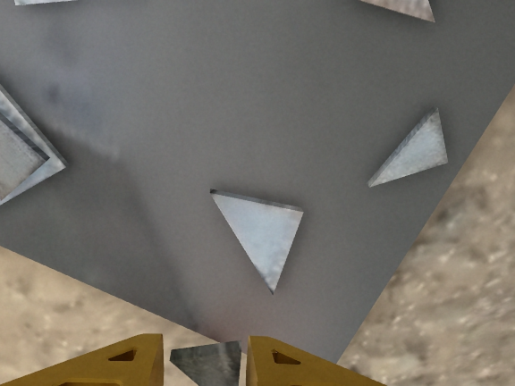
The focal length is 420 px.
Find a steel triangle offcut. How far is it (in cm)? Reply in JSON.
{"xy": [212, 368], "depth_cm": 8.9}
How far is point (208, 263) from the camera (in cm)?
14.0
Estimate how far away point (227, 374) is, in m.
0.089
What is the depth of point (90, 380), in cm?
6.8
